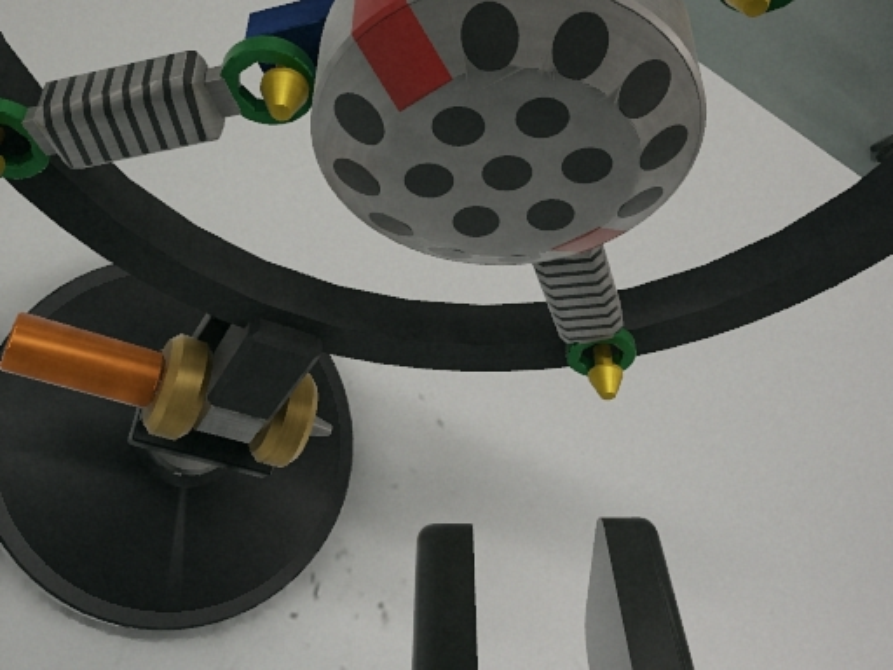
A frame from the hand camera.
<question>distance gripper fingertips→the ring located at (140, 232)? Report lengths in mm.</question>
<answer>About 139 mm.</answer>
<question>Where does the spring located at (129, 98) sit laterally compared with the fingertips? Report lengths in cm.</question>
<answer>It comes to 6.9 cm left.</answer>
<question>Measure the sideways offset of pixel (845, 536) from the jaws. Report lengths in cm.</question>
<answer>From here, 20.7 cm right.</answer>
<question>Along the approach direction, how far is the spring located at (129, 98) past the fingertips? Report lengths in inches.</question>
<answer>3.5 in ahead.</answer>
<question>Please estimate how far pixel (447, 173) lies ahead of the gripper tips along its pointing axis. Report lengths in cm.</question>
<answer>Roughly 5.9 cm.</answer>
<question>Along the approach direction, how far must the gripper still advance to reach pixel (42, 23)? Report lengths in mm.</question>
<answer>Approx. 284 mm.</answer>
